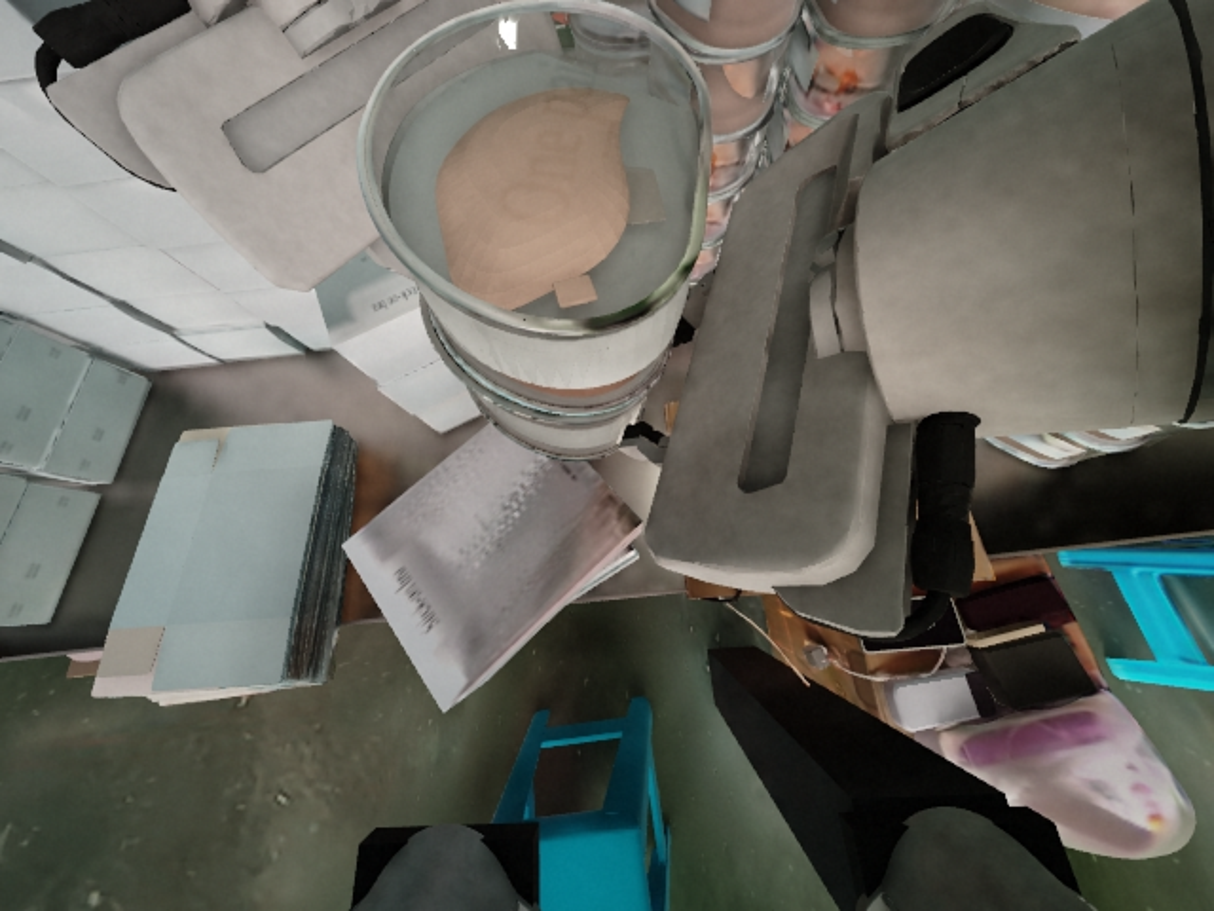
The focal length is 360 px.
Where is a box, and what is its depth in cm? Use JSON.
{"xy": [478, 557], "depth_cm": 24.7}
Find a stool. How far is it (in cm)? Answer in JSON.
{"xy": [596, 841], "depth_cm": 57.2}
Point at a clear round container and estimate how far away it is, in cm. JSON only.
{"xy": [596, 429], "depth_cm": 17.9}
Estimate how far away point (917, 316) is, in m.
0.08
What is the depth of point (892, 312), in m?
0.09
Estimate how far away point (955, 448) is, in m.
0.09
